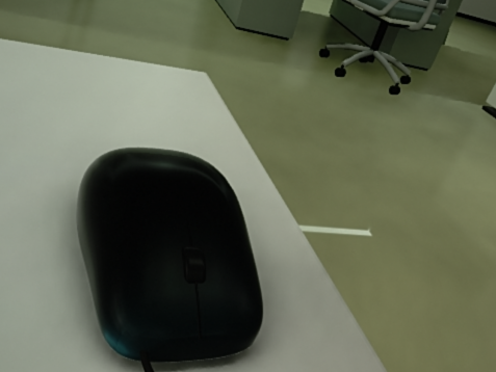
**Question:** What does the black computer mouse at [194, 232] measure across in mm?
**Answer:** ~58 mm

